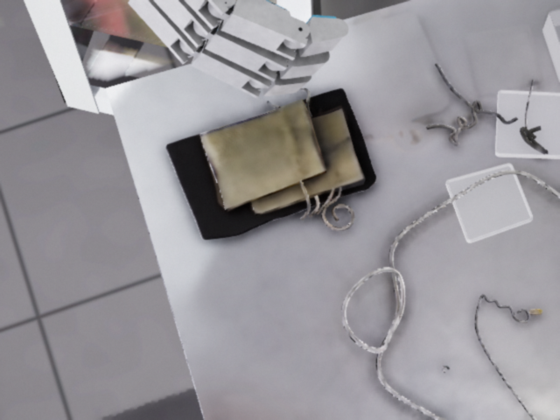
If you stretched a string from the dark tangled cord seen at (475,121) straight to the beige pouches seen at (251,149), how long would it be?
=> Looks like 17.7 cm.
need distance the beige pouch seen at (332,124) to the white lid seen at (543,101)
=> They're about 16.8 cm apart.
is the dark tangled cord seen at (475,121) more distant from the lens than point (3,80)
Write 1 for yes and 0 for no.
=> 0
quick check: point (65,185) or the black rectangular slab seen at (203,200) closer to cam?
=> The black rectangular slab seen at (203,200) is in front.
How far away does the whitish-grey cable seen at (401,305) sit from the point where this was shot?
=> I'd say 112.2 cm.
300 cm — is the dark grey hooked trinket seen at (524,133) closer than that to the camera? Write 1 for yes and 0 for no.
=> 1
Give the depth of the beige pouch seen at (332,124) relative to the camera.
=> It's about 118.7 cm away.
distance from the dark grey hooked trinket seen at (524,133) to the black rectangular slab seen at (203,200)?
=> My estimate is 25.4 cm.
